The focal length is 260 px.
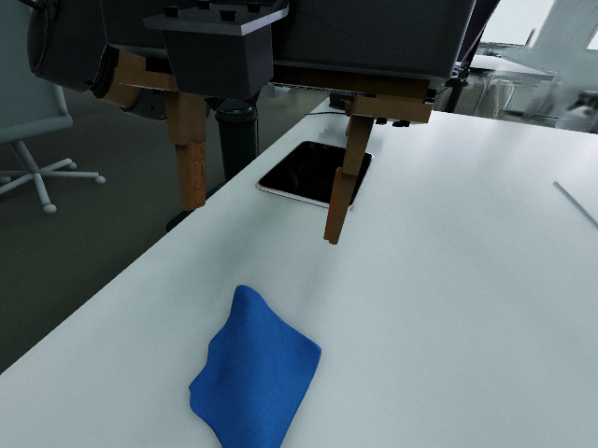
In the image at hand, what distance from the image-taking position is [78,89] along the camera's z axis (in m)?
0.229

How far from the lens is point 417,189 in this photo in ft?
1.523

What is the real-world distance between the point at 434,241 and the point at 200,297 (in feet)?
0.975

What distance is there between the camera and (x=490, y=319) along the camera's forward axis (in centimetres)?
26.1

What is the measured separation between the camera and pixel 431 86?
10.4 cm

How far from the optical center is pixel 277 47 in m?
0.092

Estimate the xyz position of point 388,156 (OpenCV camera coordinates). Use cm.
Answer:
(19.4, -14.7, 57.2)

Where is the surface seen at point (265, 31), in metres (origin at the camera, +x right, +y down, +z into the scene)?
(-0.010, -0.056, 0.077)

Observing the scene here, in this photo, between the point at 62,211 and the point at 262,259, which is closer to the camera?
the point at 262,259

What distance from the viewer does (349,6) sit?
83 mm

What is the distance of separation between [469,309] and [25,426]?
0.370 metres

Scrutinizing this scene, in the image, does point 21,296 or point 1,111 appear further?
point 1,111

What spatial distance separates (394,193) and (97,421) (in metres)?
0.442

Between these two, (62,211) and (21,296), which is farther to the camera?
(62,211)

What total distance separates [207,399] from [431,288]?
238mm

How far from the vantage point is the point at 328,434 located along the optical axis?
7.10 inches

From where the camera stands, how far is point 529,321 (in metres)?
0.262
